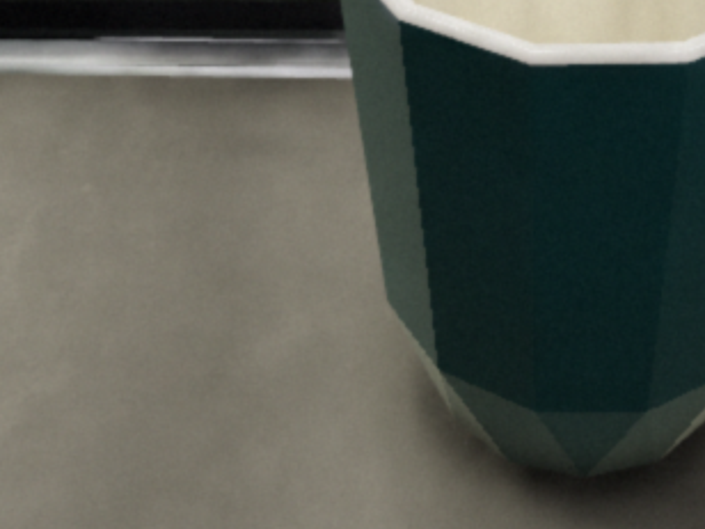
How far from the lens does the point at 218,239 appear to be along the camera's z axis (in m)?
0.380

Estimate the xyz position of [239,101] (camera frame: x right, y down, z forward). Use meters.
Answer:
(-0.027, -0.039, 0.412)

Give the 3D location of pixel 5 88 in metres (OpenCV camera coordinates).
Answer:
(-0.085, -0.043, 0.422)

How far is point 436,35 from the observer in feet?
0.812

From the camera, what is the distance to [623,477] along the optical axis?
0.327 metres

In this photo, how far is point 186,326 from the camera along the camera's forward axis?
1.188ft

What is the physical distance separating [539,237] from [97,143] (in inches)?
6.53

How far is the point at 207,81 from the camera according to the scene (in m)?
0.419

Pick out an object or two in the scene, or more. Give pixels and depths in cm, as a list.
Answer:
- dark green mug (600, 8): 32.6 cm

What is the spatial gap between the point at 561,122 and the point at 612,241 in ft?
0.089

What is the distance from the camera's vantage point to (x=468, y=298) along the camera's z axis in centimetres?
28.9

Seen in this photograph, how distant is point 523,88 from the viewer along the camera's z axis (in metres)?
0.245

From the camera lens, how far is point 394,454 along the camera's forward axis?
0.335m
